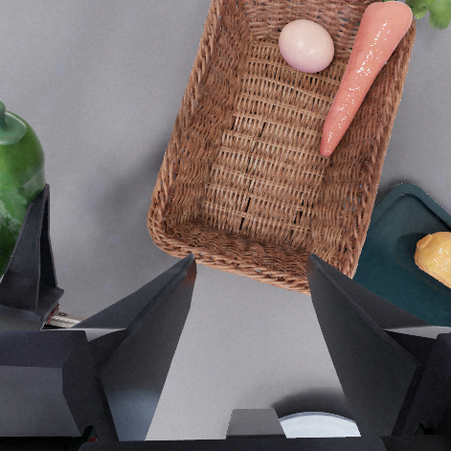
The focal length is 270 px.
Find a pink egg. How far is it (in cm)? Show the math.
Pixel: (309, 54)
Edges: (285, 25), (326, 66)
Size in the image = √((326 - 285)² + (66 - 25)²) = 58 px
True size ≈ 5.7 cm
Distance = focal length × true size / size in the image = 270 × 5.7 / 58 = 26.5 cm
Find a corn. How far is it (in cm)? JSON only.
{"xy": [444, 248], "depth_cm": 25.6}
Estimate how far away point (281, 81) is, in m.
0.299
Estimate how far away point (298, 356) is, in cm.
29.9
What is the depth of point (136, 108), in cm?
31.5
